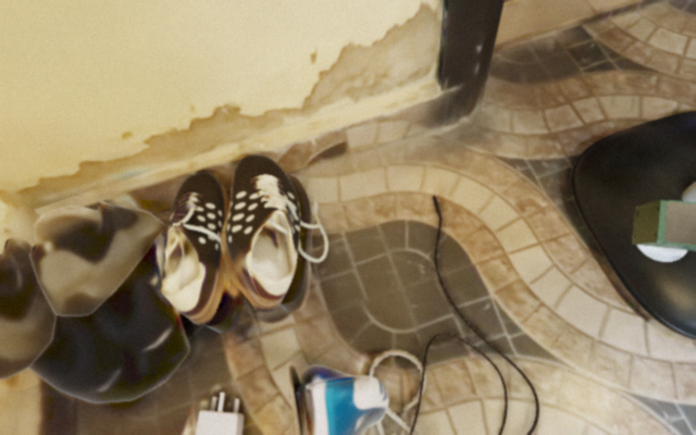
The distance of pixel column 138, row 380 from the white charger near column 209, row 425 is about 11.6 cm.
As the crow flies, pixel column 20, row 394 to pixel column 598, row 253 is 84.4 cm.
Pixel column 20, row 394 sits 57.6 cm from the camera.
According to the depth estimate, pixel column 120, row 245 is 53.9 cm from the camera.
